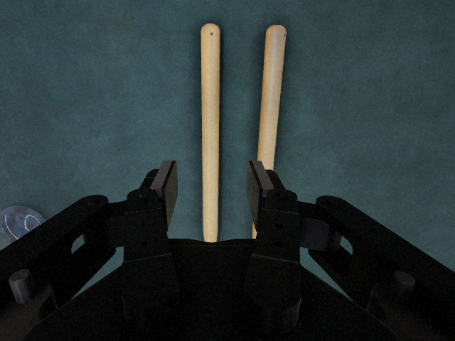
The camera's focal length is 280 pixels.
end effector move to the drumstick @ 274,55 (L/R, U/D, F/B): right 5 centimetres / up 6 centimetres / forward 10 centimetres
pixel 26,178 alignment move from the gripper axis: left 19 centimetres / down 5 centimetres
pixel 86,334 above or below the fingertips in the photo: below
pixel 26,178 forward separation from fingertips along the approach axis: 11 centimetres
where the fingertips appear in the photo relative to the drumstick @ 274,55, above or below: below
